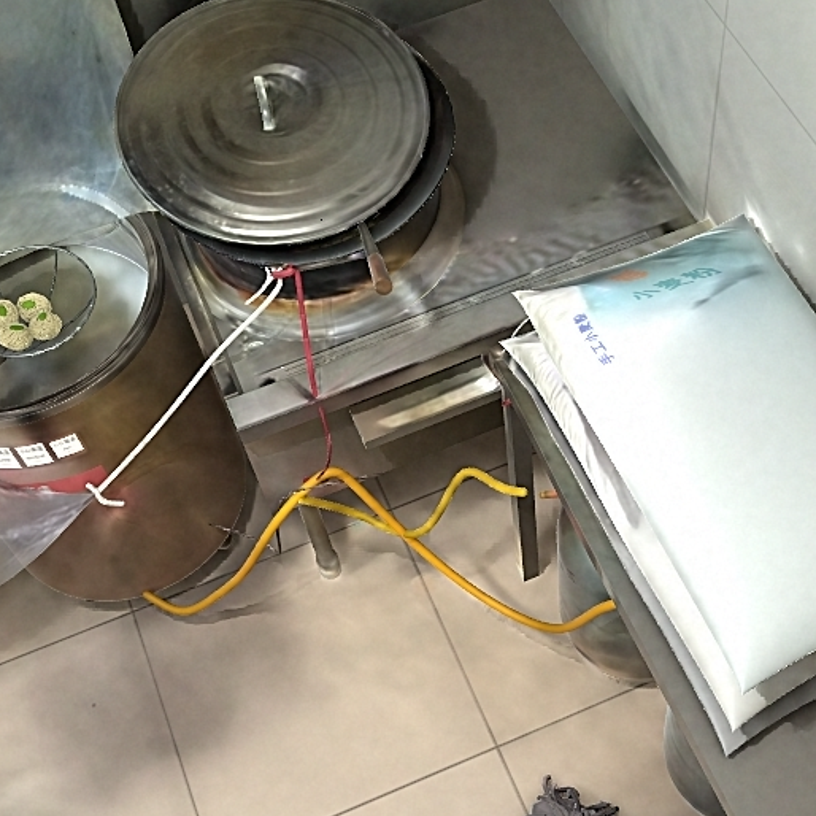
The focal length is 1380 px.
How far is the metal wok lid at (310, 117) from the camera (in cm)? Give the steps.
Real span ≈ 52.7 cm
Endpoints: (114, 117), (429, 117)
Span in pixels = 429 - 114 = 315 px
Distance from the camera = focal length * real span / span in pixels = 1380 * 52.7 / 315 = 230.9 cm
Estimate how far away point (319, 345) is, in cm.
238.9
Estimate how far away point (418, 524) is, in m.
3.042
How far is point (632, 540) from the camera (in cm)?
200.5
